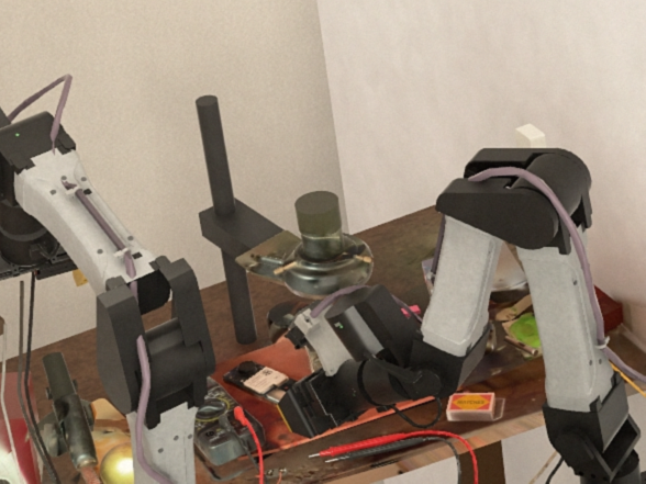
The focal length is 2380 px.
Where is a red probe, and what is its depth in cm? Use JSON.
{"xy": [347, 449], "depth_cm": 264.5}
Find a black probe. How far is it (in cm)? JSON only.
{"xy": [374, 449], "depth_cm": 263.4}
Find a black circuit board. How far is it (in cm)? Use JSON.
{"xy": [257, 386], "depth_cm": 272.9}
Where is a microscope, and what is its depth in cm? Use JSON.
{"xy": [280, 261], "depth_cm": 264.1}
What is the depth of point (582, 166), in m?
2.32
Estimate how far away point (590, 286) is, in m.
2.28
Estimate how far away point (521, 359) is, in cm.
272.5
